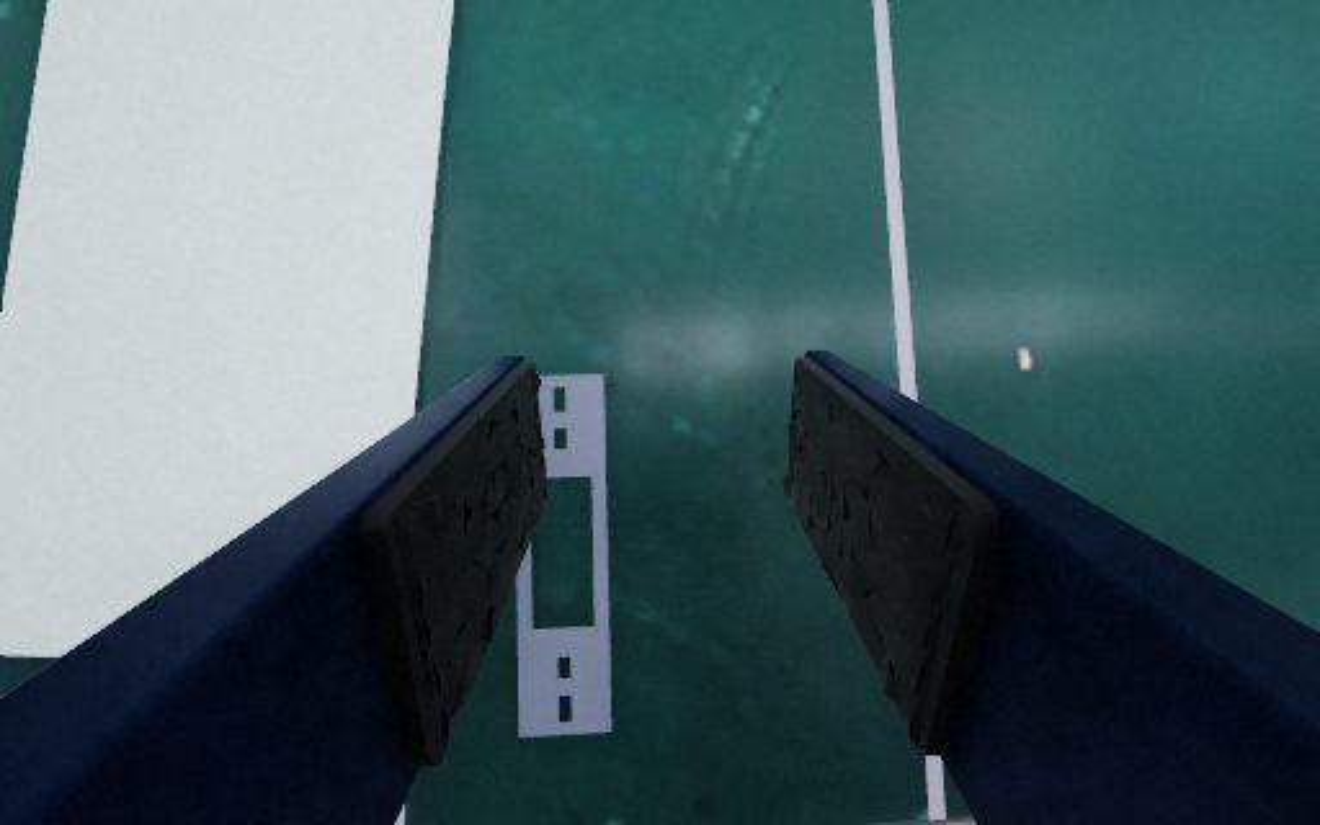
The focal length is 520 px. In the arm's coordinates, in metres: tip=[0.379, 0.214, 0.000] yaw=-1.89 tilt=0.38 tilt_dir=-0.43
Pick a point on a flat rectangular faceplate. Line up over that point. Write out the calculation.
Flat rectangular faceplate: pixel (581, 390)
Where the gripper would land: (656, 432)
Offset right in the image ≈ -0.017 m
Offset up in the image ≈ 0.010 m
Image right, in the arm's axes = (cos(yaw), sin(yaw)) = (cos(-1.89), sin(-1.89)) = (-0.314, -0.949)
Image up, in the arm's axes = (-sin(yaw), cos(yaw)) = (0.949, -0.314)
Move = offset right × image right + offset up × image up = -0.017 × (-0.314, -0.949) + 0.010 × (0.949, -0.314) = (0.015, 0.013) m
Target = tip + move = (0.379, 0.214) + (0.015, 0.013) = (0.394, 0.227) m
Distance to move = √(0.015² + 0.013²) = 0.01985 m
Lined up already (within 0.02 m)? 0.01985 < 0.02, so yes
